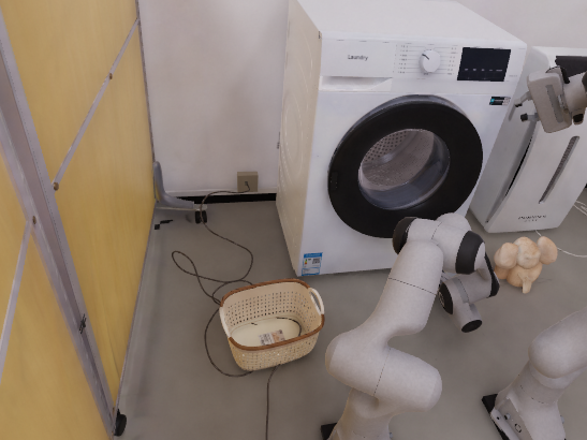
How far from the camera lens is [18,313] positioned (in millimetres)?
568

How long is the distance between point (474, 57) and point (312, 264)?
82.3 cm

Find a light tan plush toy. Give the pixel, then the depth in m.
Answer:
[511, 260], 1.612 m

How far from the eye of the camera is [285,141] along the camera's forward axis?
5.453ft

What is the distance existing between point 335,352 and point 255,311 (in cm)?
55.8

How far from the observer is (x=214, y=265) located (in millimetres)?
1663

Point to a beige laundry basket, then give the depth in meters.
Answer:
[274, 348], 1.244 meters

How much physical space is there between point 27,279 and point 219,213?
1.293 meters

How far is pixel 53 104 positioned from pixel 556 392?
1.265 meters

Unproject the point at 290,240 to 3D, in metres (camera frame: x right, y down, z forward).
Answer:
(-0.009, 0.081, 1.690)

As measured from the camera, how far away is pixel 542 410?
113.0 centimetres

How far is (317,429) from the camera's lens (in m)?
1.192

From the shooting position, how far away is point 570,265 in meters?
1.800

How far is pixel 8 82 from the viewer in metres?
0.575

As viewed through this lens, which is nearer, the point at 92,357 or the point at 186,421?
the point at 92,357

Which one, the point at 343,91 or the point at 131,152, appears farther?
the point at 131,152

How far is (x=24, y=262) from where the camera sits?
61.1 cm

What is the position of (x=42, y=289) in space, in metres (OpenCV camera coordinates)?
(-0.371, 0.104, 0.686)

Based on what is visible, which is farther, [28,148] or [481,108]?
[481,108]

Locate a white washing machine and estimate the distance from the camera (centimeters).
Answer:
(394,133), 128.7 centimeters
